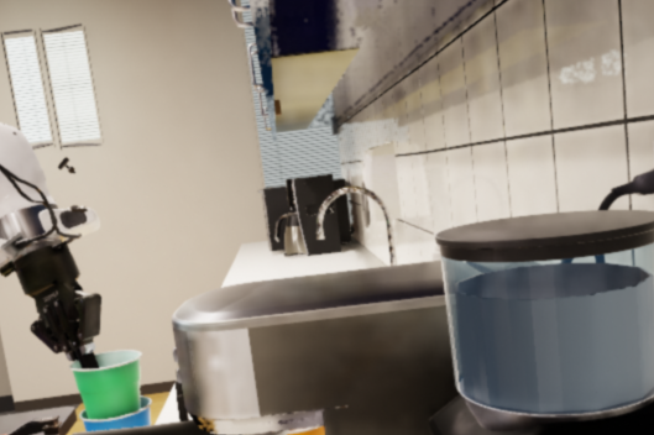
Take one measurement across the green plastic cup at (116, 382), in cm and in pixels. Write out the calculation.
Actual size ≈ 7.7 cm
Edges: (79, 390), (140, 378)
Size in pixels = sqrt((140 - 79)^2 + (390 - 378)^2) = 62 px
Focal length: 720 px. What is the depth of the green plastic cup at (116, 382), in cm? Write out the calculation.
Distance from the camera = focal length * actual size / size in pixels = 720 * 7.7 / 62 = 89.4 cm
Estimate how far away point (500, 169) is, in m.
1.189
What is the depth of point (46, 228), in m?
0.928
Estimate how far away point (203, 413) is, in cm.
51.4
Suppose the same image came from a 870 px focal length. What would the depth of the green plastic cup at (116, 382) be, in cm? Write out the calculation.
Distance from the camera = focal length * actual size / size in pixels = 870 * 7.7 / 62 = 108.0 cm
